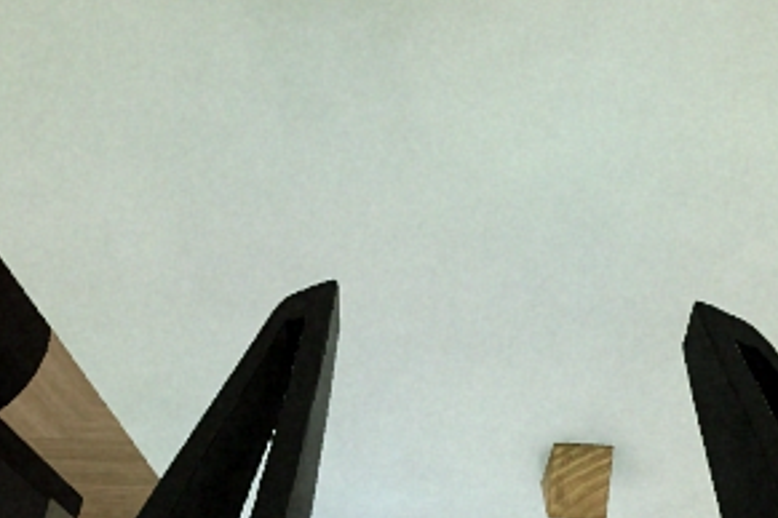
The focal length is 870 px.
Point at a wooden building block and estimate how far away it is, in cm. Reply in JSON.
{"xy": [584, 495], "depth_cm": 35.4}
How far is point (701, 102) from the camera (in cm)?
19.1
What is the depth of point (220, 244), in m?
0.24
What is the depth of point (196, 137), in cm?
20.5
